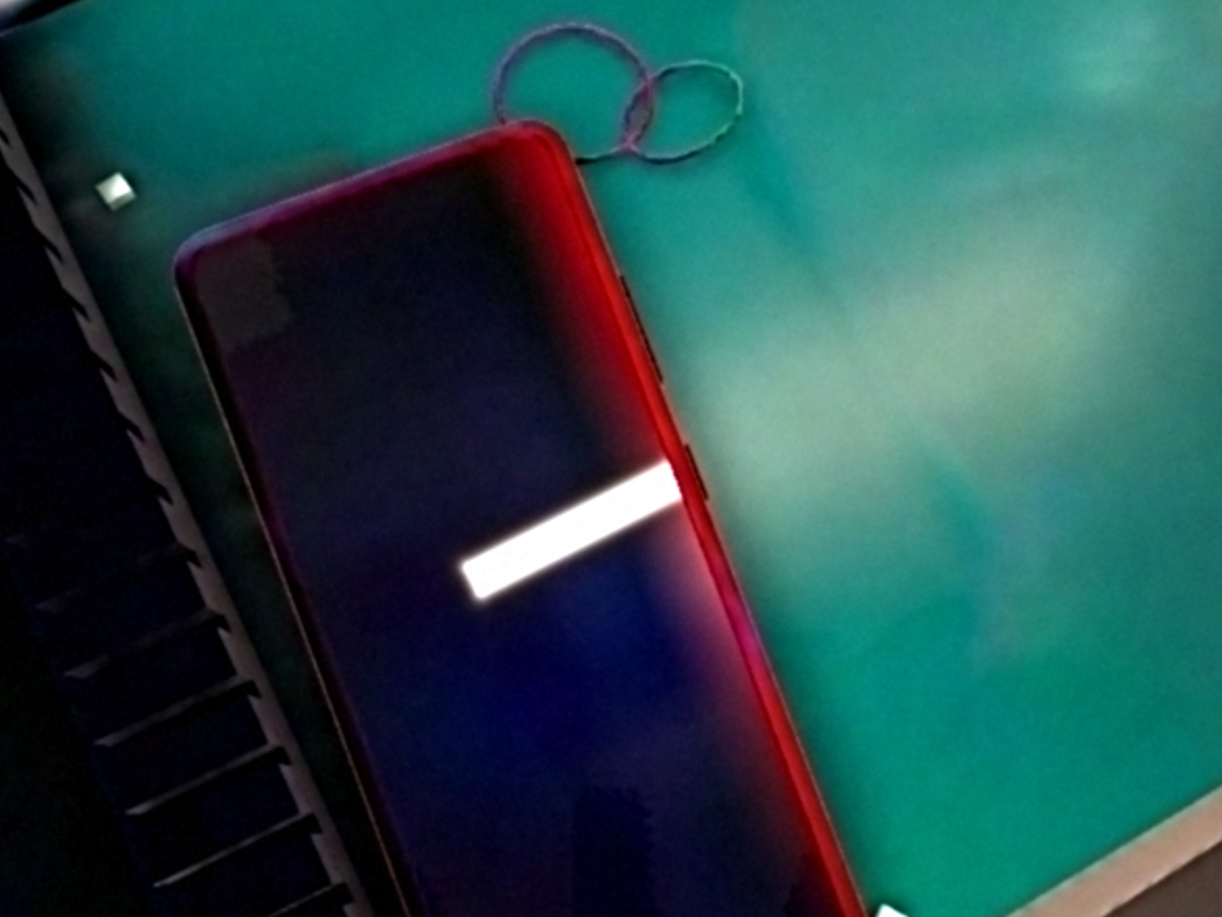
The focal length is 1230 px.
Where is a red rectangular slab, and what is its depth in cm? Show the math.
Pixel: (406, 383)
Edges: (326, 694), (722, 546)
Span in pixels = √((722 − 326)² + (694 − 546)²) = 423 px
Actual span ≈ 7.5 cm
Distance from the camera = focal length × actual span / span in pixels = 1230 × 7.5 / 423 = 21.8 cm
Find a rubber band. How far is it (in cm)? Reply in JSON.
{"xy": [641, 67], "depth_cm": 25.0}
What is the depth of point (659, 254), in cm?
24.5
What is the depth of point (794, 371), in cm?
24.1
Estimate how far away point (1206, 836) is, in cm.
22.9
